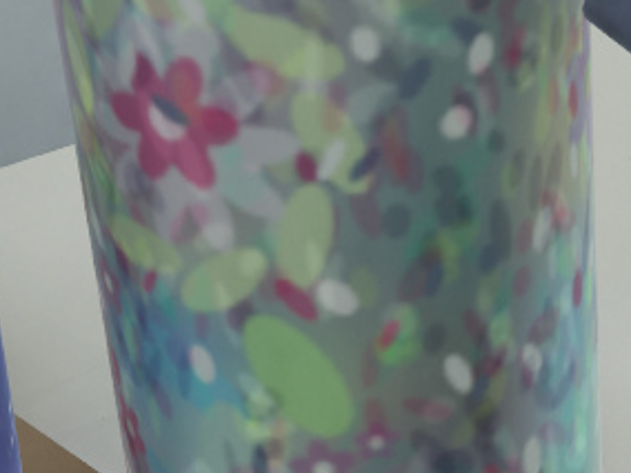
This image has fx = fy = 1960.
**Question:** What's the range from the camera to pixel (192, 180) in inches? Digits only.
**Answer:** 12.7

**Question:** How far does the camera sit from the floral patterned container @ (312, 260) in inches? Digits only.
**Answer:** 12.7

**Question:** Pixel (212, 265) — depth in inches? Digits only.
**Answer:** 12.9

**Question:** Of pixel (52, 471) and pixel (369, 378), is the latter farther from the camera?
**Answer:** no

**Question:** Judging from the image, how far is pixel (212, 265) from the floral patterned container @ (312, 260) in inches? Digits only.
**Answer:** 0.7

**Question:** how far is pixel (192, 180) from pixel (154, 36) in real life
[inches] Digits only.
**Answer:** 1.0

**Question:** In three-dimensional space, how far apart are pixel (369, 378) and pixel (52, 471) in inches? Digits only.
**Answer:** 5.0

**Question:** How far does the camera sit from pixel (558, 298) in inches? Digits only.
**Answer:** 13.6

